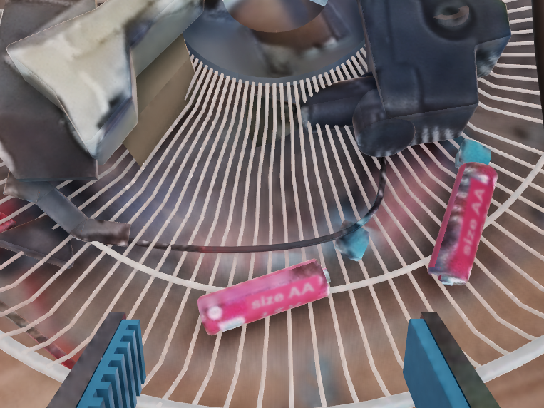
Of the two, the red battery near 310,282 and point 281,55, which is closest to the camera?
The red battery near 310,282
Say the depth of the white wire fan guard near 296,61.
~7.4 in
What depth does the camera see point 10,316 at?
~6.5 in
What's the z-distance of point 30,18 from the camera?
~6.9 in
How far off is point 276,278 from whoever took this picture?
~6.4 in
